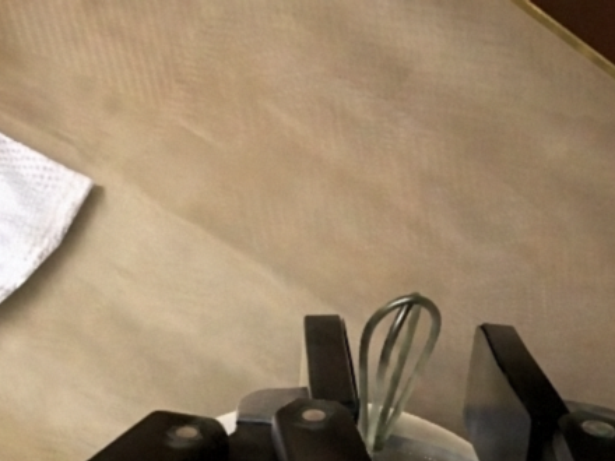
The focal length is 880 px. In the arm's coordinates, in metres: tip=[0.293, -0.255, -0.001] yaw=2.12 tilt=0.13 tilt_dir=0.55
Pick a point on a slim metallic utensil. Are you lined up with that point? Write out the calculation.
Slim metallic utensil: pixel (375, 444)
Spot straight below the gripper: (368, 225)
Gap right in the image ≈ -0.001 m
Gap up in the image ≈ -0.028 m
Image right, in the arm's axes = (cos(yaw), sin(yaw)) = (cos(2.12), sin(2.12)) = (-0.522, 0.853)
Image up, in the arm's axes = (-sin(yaw), cos(yaw)) = (-0.853, -0.522)
Move = gap right × image right + gap up × image up = -0.001 × (-0.522, 0.853) + (-0.028) × (-0.853, -0.522) = (0.024, 0.014) m
Target = tip + move = (0.293, -0.255) + (0.024, 0.014) = (0.317, -0.241) m
Length of the move = √(0.024² + 0.014²) = 0.028 m
Lined up (within 0.02 m)? 0.028 ≥ 0.02, so no
